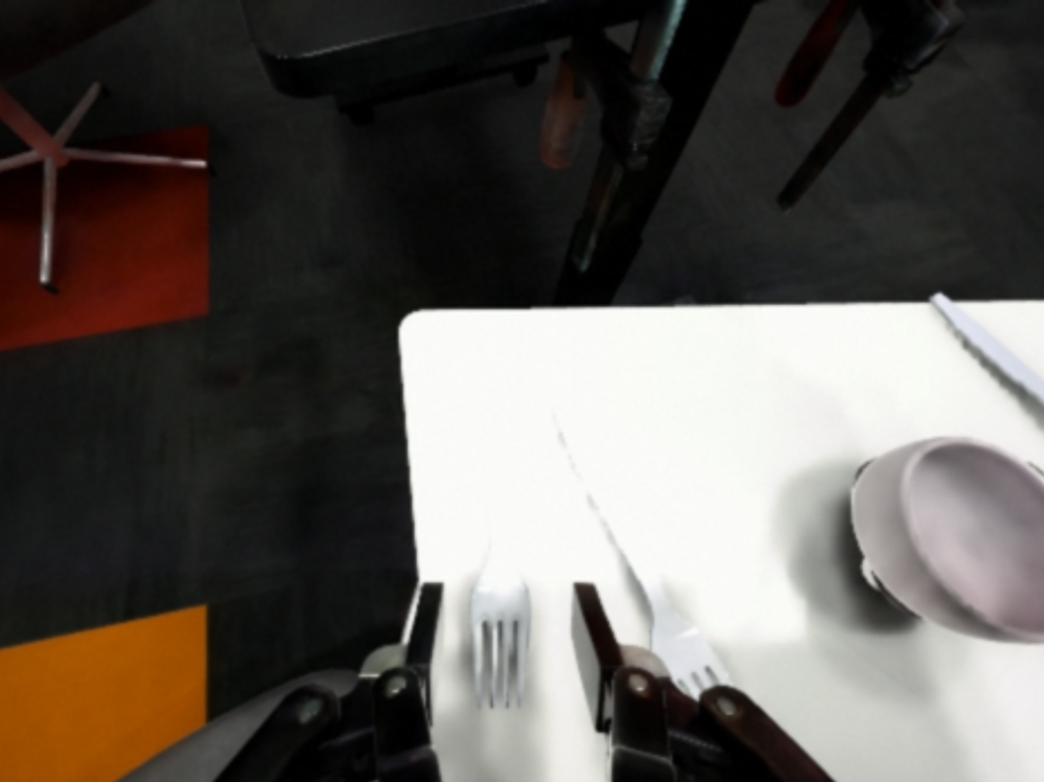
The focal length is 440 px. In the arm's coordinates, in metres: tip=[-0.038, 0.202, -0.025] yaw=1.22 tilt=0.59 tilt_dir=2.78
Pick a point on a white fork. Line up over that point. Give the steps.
White fork: pixel (500, 590)
Spot straight below the gripper: (502, 597)
Offset right in the picture ≈ -0.001 m
Offset up in the picture ≈ 0.003 m
Picture right, in the arm's axes = (cos(yaw), sin(yaw)) = (cos(1.22), sin(1.22)) = (0.344, 0.939)
Picture up, in the arm's axes = (-sin(yaw), cos(yaw)) = (-0.939, 0.344)
Move = offset right × picture right + offset up × picture up = -0.001 × (0.344, 0.939) + 0.003 × (-0.939, 0.344) = (-0.003, 0.000) m
New position = tip + move = (-0.038, 0.202) + (-0.003, 0.000) = (-0.041, 0.202) m
Length of the move = √((-0.003)² + 0.000²) = 0.003 m
Lined up to begin with (within 0.02 m)? 0.003 < 0.02, so yes
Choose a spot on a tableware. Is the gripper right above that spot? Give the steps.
Tableware: pixel (1011, 525)
Spot straight below the gripper: (502, 597)
Offset right in the picture ≈ 0.211 m
Offset up in the picture ≈ 0.027 m
Picture right, in the arm's axes = (cos(yaw), sin(yaw)) = (cos(1.22), sin(1.22)) = (0.344, 0.939)
Picture up, in the arm's axes = (-sin(yaw), cos(yaw)) = (-0.939, 0.344)
Move = offset right × picture right + offset up × picture up = 0.211 × (0.344, 0.939) + 0.027 × (-0.939, 0.344) = (0.047, 0.207) m
New position = tip + move = (-0.038, 0.202) + (0.047, 0.207) = (0.009, 0.409) m
Length of the move = √(0.047² + 0.207²) = 0.212 m
Lined up (within 0.02 m)? 0.212 ≥ 0.02, so no
